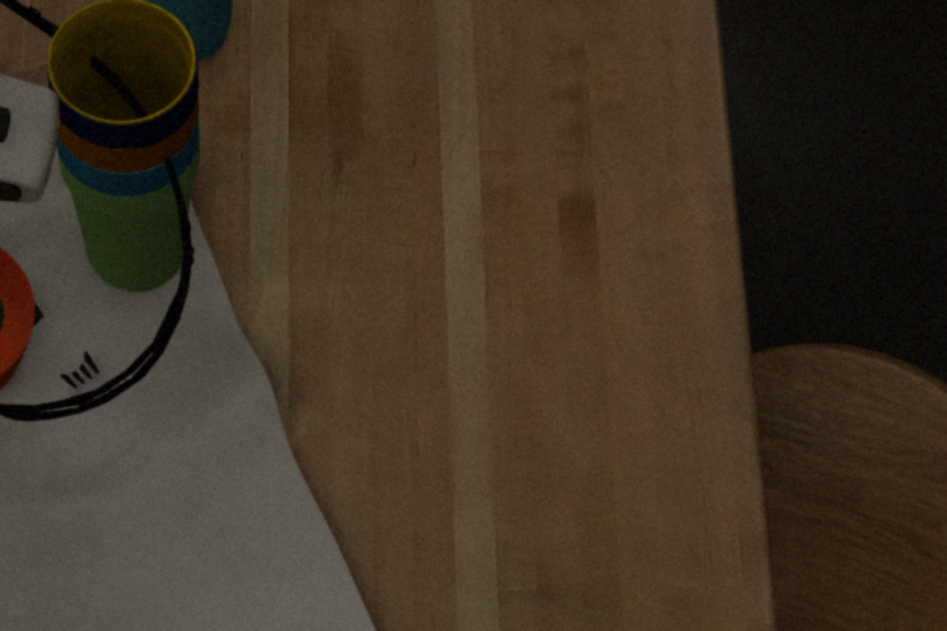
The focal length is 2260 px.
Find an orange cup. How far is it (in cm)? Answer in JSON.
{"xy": [107, 157], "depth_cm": 132.7}
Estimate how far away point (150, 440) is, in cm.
145.1
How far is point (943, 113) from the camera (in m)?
2.76
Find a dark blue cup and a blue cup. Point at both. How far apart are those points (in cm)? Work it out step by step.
Dark blue cup: at (154, 126), depth ≈ 130.4 cm
Blue cup: at (136, 180), depth ≈ 135.2 cm
Offset across the image ≈ 3.0 cm
Depth offset = 135.2 − 130.4 = 4.8 cm
Straight-line distance = √(offset across the image² + depth offset²) = √(3.0² + 4.8²) = 5.7 cm
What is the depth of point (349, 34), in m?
1.60
